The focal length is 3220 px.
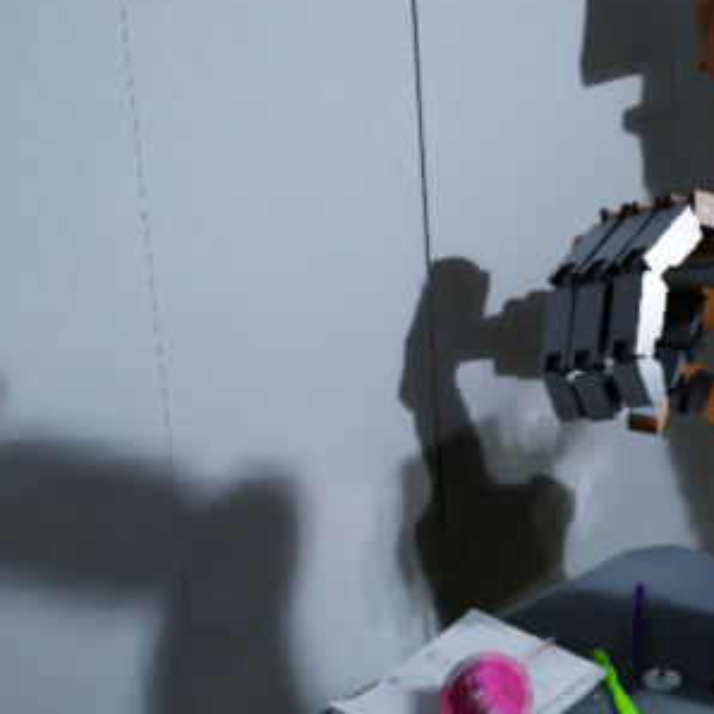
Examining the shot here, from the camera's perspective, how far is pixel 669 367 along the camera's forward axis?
250.1 centimetres

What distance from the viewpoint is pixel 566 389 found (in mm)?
2377

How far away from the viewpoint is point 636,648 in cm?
297.2

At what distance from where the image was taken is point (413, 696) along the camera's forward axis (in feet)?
9.511

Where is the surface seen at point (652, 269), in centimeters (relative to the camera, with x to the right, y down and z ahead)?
(21.4, -6.3, 232.7)

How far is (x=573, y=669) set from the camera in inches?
115.44

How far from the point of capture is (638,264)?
2.336 meters

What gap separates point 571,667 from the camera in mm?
2936

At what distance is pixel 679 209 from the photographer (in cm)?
236.0

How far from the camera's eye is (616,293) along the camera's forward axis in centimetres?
233.9

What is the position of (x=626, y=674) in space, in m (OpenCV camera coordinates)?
(0.245, 0.289, 2.918)
